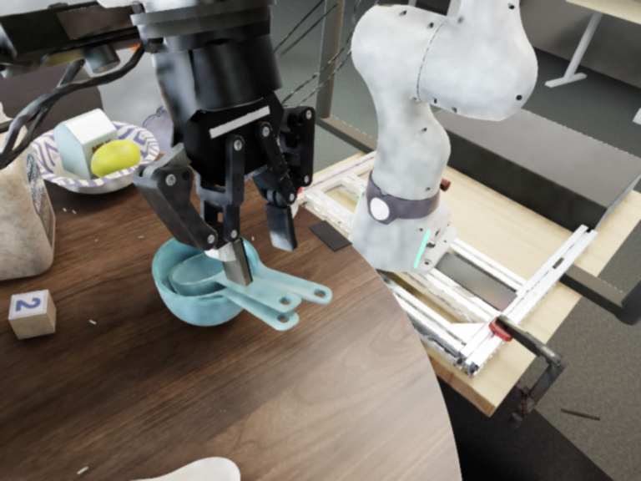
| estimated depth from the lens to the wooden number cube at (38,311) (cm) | 37.8 |
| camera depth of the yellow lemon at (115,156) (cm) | 52.0 |
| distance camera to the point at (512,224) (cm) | 101.8 |
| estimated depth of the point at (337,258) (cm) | 51.2 |
